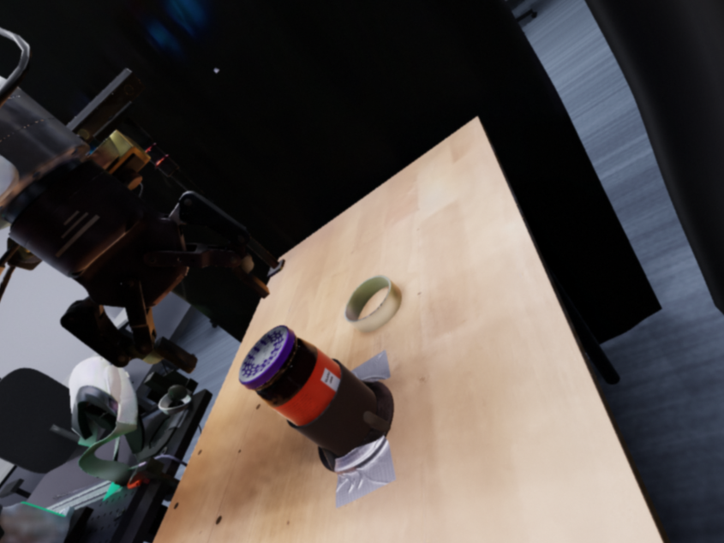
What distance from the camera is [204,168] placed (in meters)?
0.98

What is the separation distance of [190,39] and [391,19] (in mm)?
402

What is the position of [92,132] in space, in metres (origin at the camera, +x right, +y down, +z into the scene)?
(-0.529, -0.272, 0.801)

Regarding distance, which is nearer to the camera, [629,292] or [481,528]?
[481,528]

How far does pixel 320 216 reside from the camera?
104.1 cm

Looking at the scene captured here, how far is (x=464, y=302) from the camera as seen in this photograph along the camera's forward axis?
1.457ft

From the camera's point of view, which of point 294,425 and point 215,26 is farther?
point 215,26

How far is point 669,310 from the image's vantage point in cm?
117.3

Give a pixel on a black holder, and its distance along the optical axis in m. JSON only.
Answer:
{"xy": [344, 430], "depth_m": 0.375}

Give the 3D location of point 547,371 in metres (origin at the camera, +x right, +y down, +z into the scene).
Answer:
(0.150, 0.081, 0.318)

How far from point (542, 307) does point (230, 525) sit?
0.42 m

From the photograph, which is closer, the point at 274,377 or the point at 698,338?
the point at 274,377

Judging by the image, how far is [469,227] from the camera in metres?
0.55

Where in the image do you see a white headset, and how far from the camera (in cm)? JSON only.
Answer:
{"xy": [95, 374], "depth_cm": 77.9}

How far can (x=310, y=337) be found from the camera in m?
0.64

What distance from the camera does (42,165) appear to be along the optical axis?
251mm

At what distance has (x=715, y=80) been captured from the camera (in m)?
0.53

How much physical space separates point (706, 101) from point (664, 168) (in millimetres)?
297

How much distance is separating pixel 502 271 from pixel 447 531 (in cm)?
26.2

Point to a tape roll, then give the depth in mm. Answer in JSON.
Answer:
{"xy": [396, 300], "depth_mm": 524}

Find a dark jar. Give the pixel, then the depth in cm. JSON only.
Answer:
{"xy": [301, 399], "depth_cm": 35.5}
